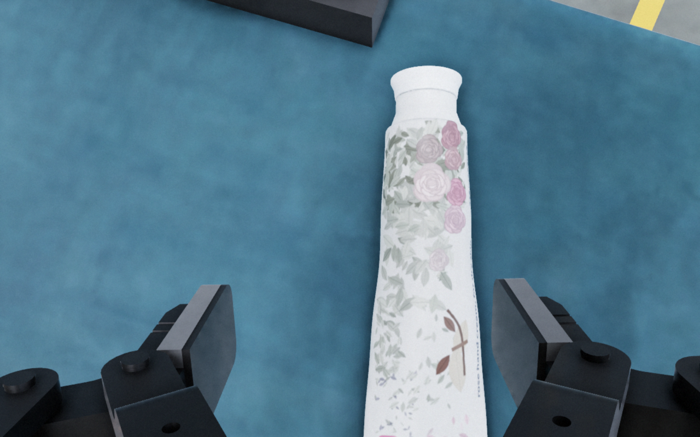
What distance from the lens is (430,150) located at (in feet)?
0.77

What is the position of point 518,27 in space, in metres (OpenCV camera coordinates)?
(0.081, -0.093, 0.283)

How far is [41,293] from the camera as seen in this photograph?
0.861ft

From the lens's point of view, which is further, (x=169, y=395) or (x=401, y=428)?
(x=401, y=428)

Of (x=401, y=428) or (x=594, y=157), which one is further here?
(x=594, y=157)

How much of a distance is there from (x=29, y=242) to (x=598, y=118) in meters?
0.27

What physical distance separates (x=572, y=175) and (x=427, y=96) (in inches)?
3.12

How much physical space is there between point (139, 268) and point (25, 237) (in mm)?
56

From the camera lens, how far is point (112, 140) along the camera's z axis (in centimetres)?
27.8

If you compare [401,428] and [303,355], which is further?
[303,355]

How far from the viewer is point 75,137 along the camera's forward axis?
0.28 meters

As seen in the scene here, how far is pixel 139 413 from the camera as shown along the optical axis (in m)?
0.08

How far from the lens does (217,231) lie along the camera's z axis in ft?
0.87

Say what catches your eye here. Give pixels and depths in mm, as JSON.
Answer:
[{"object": "white tube", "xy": [415, 302], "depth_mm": 229}]

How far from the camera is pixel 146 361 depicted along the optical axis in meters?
0.11

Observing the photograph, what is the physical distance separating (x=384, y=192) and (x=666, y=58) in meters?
0.15

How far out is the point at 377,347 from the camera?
0.767ft

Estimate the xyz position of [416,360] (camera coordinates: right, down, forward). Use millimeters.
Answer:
(26, 55, 226)
